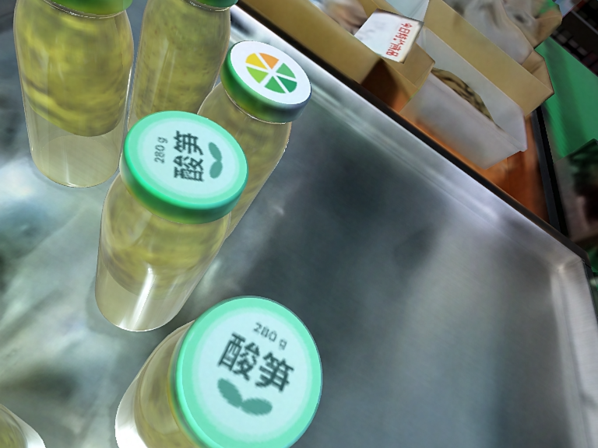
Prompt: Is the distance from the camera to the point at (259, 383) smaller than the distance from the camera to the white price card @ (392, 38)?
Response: Yes.

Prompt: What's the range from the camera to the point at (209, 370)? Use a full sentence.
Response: Looking through the camera, the point at (209, 370) is about 11.4cm away.

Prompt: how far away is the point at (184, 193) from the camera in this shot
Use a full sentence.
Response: The depth of the point at (184, 193) is 14.2cm.

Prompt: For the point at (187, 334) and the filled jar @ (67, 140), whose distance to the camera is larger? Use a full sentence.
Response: As for the point at (187, 334) and the filled jar @ (67, 140), the farther away is the filled jar @ (67, 140).

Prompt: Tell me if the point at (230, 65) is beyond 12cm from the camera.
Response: Yes.

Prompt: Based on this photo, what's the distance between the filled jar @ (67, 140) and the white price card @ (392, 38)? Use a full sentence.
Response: The real-world distance between the filled jar @ (67, 140) and the white price card @ (392, 38) is approximately 50.6cm.

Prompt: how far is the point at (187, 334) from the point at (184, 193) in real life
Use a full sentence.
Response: The direct distance between the point at (184, 193) and the point at (187, 334) works out to 5.4cm.

